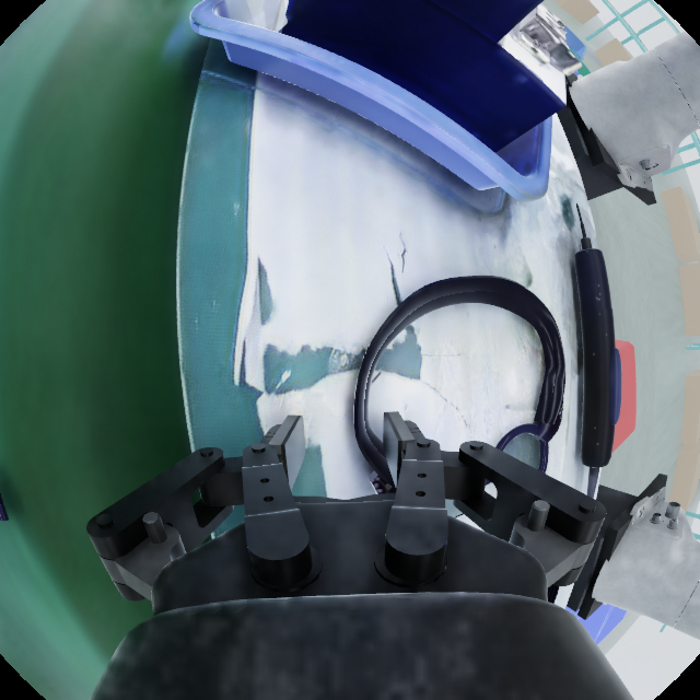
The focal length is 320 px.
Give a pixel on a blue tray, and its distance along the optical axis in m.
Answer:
(241,34), 0.098 m

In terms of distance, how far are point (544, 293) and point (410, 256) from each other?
0.12 metres

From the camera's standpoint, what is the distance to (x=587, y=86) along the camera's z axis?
0.22 meters

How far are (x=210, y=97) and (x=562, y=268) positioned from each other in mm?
287

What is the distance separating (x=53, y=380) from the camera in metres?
0.12

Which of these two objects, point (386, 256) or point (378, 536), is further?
point (386, 256)

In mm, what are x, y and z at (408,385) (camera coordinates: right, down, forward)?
(32, 20, 174)

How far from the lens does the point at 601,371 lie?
200 millimetres

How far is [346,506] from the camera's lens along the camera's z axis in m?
0.08

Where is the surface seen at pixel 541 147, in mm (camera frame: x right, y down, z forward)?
(126, -134, 154)

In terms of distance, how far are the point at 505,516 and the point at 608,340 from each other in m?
0.21

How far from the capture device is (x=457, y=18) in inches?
3.80

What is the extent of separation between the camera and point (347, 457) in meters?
0.16

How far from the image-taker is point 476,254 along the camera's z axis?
19.0 cm

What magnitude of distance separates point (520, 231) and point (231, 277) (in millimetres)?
201

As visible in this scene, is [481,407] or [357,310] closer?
[357,310]

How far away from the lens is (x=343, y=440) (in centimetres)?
16.3
